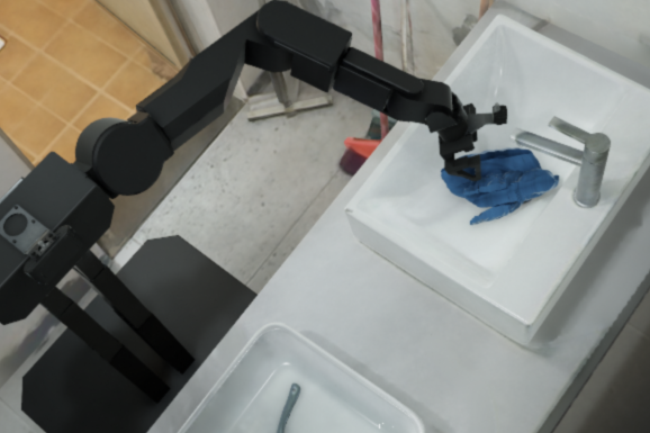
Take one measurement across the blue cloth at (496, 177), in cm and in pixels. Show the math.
Actual span: about 16.6 cm
Edge pixels: (463, 197), (535, 156)
Apparent span = sqrt((535 - 463)^2 + (197 - 156)^2) = 83 px
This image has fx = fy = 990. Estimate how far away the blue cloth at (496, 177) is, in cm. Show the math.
Distance from the camera = focal length * actual span / apparent span = 990 * 16.6 / 83 = 198.0 cm
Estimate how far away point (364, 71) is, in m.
1.74
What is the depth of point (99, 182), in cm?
161.8
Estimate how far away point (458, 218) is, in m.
1.95
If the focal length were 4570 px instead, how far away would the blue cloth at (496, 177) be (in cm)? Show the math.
Distance from the camera = focal length * actual span / apparent span = 4570 * 16.6 / 83 = 914.0 cm
